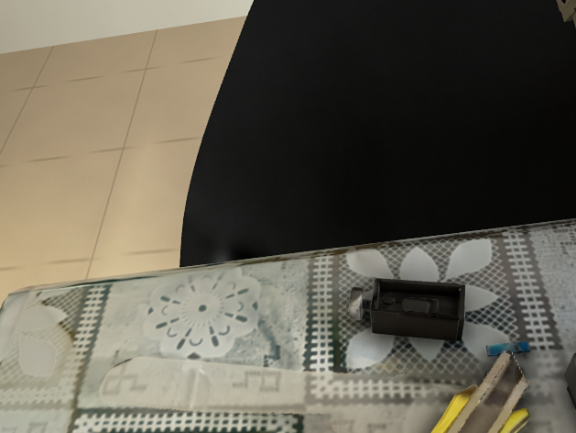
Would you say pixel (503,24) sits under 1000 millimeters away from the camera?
yes

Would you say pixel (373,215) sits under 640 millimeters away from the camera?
no

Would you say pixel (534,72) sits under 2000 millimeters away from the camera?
yes

